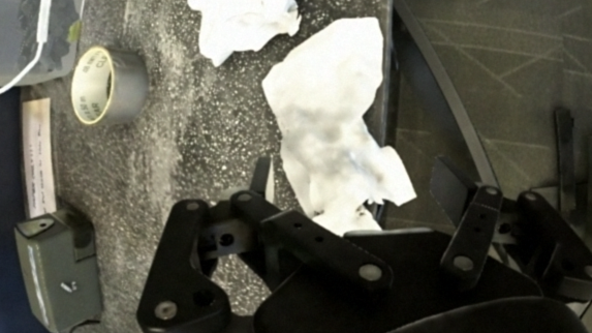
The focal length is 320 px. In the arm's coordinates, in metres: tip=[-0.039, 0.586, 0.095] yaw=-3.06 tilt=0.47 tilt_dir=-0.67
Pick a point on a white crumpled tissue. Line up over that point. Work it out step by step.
White crumpled tissue: pixel (301, 86)
Going straight down, the gripper lands at: (362, 156)
Error right in the picture ≈ -0.045 m
Error up in the picture ≈ 0.048 m
Picture right, in the arm's axes = (cos(yaw), sin(yaw)) = (cos(-3.06), sin(-3.06)) = (-0.997, -0.082)
Picture up, in the arm's axes = (-sin(yaw), cos(yaw)) = (0.082, -0.997)
Move = error right · picture right + error up · picture up = -0.045 · (-0.997, -0.082) + 0.048 · (0.082, -0.997) = (0.049, -0.044) m
Goal = tip + move = (-0.039, 0.586) + (0.049, -0.044) = (0.010, 0.542) m
Distance to move = √(0.049² + (-0.044)²) = 0.066 m
Lined up already (within 0.02 m)? 0.066 ≥ 0.02, so no
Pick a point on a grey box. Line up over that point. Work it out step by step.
Grey box: pixel (72, 271)
Going straight down, the gripper lands at: (362, 156)
Error right in the picture ≈ -0.366 m
Error up in the picture ≈ -0.166 m
Picture right, in the arm's axes = (cos(yaw), sin(yaw)) = (cos(-3.06), sin(-3.06)) = (-0.997, -0.082)
Picture up, in the arm's axes = (-sin(yaw), cos(yaw)) = (0.082, -0.997)
Move = error right · picture right + error up · picture up = -0.366 · (-0.997, -0.082) + (-0.166) · (0.082, -0.997) = (0.351, 0.196) m
Goal = tip + move = (-0.039, 0.586) + (0.351, 0.196) = (0.312, 0.782) m
Distance to move = √(0.351² + 0.196²) = 0.402 m
Lined up already (within 0.02 m)? 0.402 ≥ 0.02, so no
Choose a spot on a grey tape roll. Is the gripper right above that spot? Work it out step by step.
Grey tape roll: pixel (85, 100)
Going straight down, the gripper lands at: (362, 156)
Error right in the picture ≈ -0.303 m
Error up in the picture ≈ 0.054 m
Picture right, in the arm's axes = (cos(yaw), sin(yaw)) = (cos(-3.06), sin(-3.06)) = (-0.997, -0.082)
Picture up, in the arm's axes = (-sin(yaw), cos(yaw)) = (0.082, -0.997)
Move = error right · picture right + error up · picture up = -0.303 · (-0.997, -0.082) + 0.054 · (0.082, -0.997) = (0.307, -0.029) m
Goal = tip + move = (-0.039, 0.586) + (0.307, -0.029) = (0.268, 0.557) m
Distance to move = √(0.307² + (-0.029)²) = 0.308 m
Lined up (within 0.02 m)? 0.308 ≥ 0.02, so no
